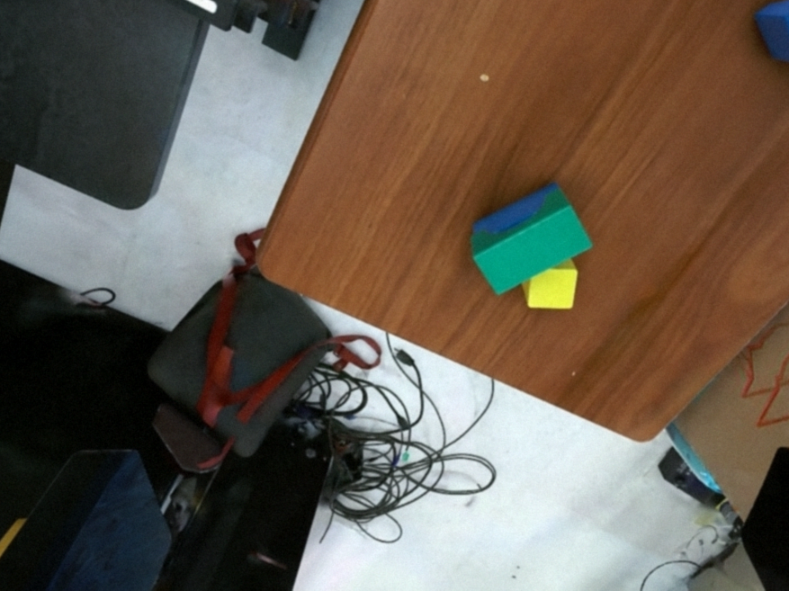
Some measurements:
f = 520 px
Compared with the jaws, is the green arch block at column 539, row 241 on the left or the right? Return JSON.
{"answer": "right"}
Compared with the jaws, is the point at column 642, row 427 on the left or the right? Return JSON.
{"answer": "right"}
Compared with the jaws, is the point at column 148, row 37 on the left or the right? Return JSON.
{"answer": "left"}
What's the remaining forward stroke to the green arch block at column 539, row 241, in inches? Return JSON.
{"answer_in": 7.4}
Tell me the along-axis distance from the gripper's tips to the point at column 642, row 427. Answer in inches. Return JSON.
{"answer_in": 9.1}
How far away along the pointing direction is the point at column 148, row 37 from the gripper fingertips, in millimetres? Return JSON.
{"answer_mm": 266}
